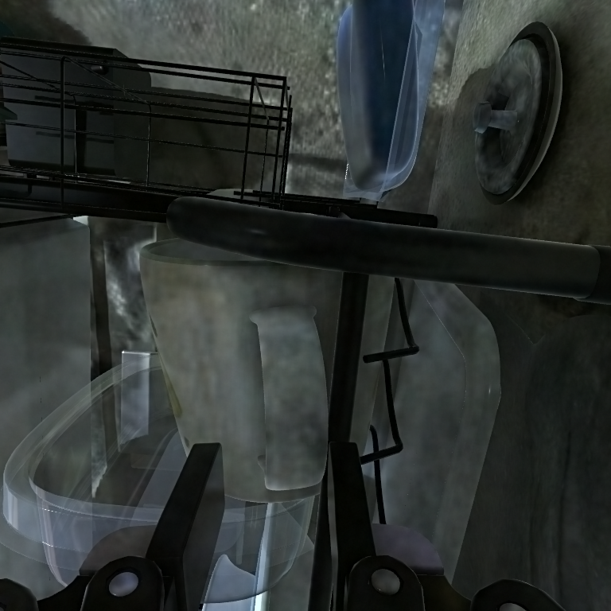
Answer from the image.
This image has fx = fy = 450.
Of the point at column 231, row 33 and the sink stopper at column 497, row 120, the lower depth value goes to the sink stopper at column 497, row 120.
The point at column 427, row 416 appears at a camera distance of 221mm.
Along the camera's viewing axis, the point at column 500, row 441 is 197mm out.
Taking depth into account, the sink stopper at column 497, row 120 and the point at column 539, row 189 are 42mm apart.
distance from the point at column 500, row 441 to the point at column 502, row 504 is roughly 26mm
